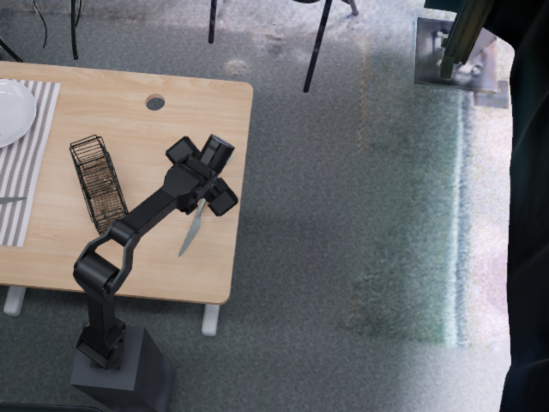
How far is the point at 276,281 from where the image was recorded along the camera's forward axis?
2222mm

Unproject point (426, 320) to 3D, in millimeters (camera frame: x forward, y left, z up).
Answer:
(2186, -486, -366)

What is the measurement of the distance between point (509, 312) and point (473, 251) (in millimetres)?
310

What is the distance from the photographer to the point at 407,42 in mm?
2603

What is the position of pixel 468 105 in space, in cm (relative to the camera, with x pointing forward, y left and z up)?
(250.3, -71.1, 36.9)

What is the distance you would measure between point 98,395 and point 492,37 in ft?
6.315

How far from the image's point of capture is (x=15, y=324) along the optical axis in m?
2.145

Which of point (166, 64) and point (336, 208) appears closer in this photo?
point (336, 208)

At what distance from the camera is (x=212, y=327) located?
2.109 m

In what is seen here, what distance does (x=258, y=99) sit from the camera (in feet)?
8.164

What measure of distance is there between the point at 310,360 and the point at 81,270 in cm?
110.5

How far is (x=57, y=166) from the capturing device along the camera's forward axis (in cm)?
169.3

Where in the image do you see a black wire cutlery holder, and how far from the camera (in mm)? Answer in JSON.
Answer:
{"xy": [87, 196], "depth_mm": 1594}

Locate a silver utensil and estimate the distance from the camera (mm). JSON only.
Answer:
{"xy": [187, 240], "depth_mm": 1622}

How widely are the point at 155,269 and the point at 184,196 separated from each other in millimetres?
356

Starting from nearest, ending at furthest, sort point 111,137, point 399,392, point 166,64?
1. point 111,137
2. point 399,392
3. point 166,64

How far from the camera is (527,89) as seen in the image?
219.2 cm

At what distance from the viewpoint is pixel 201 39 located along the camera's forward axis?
2583 mm

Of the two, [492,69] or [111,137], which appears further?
[492,69]
